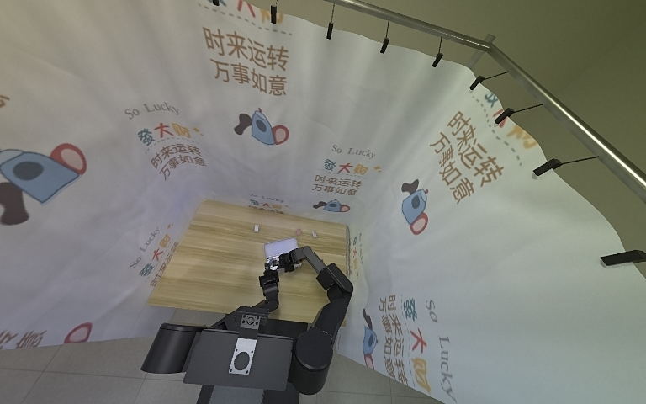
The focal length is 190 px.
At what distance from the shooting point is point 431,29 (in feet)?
1.64

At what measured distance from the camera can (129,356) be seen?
1.32m

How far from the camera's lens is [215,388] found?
557mm

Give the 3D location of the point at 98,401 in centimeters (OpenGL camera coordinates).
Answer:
(-142.1, -126.6, -119.1)

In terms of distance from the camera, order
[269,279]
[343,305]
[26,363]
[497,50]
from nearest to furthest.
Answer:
[497,50], [343,305], [269,279], [26,363]

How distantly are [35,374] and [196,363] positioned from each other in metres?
1.79

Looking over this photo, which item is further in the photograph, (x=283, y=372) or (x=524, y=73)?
(x=283, y=372)

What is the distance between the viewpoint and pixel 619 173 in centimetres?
26.4

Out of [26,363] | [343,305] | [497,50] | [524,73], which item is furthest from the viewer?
[26,363]

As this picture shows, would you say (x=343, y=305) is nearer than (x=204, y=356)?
No

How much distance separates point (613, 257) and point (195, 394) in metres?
2.05

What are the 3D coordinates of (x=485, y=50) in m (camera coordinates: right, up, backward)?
(0.455, 0.425, -0.526)

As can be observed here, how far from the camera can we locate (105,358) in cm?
129.6

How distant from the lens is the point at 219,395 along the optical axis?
552 millimetres

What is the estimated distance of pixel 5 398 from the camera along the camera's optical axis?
1.13 metres

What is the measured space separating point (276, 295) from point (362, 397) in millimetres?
1293

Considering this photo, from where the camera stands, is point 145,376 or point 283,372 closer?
point 283,372

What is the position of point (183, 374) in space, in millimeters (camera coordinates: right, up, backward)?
(-985, -1217, -1330)

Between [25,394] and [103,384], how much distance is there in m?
0.39

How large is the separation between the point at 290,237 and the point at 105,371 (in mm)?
1550

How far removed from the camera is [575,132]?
1.036 feet

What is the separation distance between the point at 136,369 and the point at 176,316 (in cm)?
34.1

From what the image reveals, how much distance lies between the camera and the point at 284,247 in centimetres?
119.3
